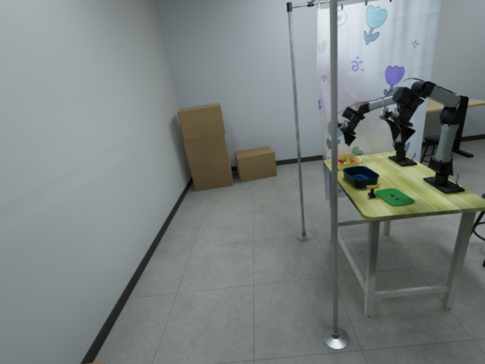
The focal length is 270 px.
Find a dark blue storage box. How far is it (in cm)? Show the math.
Location: (364, 173)
Edge pixels: (344, 177), (379, 177)
Size in pixels = 379 - 344 = 35 px
Real size ≈ 22.1 cm
Distance from the camera = focal length × real size / size in pixels = 270 × 22.1 / 35 = 170.5 cm
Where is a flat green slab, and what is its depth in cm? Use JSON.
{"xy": [395, 197], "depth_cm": 147.1}
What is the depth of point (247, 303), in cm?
191.1
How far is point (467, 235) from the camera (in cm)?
142.5
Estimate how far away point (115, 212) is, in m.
2.105
